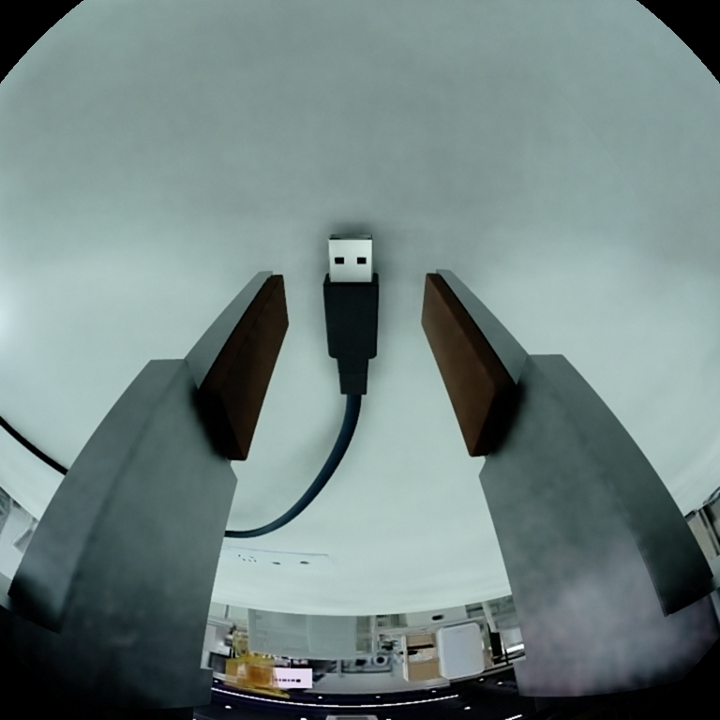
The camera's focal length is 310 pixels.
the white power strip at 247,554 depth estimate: 25.4 centimeters
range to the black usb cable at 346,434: 12.6 centimeters
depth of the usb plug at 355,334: 9.4 centimeters
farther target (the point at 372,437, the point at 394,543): the point at 394,543
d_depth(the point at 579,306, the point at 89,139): 4.4 centimeters
